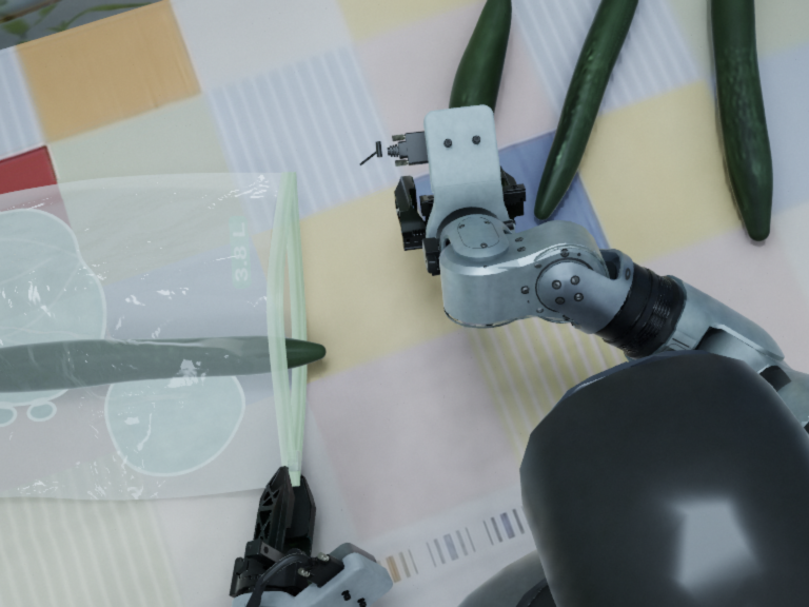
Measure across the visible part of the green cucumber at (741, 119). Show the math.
Physical size ≈ 3.9 cm
Opposite edges: (719, 122), (765, 117)
Size in the image = √((765 − 719)² + (122 − 117)²) = 46 px
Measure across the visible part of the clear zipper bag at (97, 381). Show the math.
Physical size ≈ 27.0 cm
Opposite edges: (88, 179), (103, 500)
Size in the image = √((103 − 88)² + (500 − 179)²) = 321 px
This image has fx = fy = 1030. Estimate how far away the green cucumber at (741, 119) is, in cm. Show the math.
Distance from the camera = focal length × physical size / size in the image = 1030 × 3.9 / 46 = 87.3 cm
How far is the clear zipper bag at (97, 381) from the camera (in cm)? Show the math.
Distance from the camera = focal length × physical size / size in the image = 1030 × 27.0 / 321 = 86.6 cm
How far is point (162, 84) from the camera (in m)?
0.930
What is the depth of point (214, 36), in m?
0.941
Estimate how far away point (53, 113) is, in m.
0.921
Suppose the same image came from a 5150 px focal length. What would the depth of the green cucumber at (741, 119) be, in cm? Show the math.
Distance from the camera = focal length × physical size / size in the image = 5150 × 3.9 / 46 = 436.6 cm
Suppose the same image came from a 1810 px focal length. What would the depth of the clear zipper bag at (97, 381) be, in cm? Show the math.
Distance from the camera = focal length × physical size / size in the image = 1810 × 27.0 / 321 = 152.2 cm
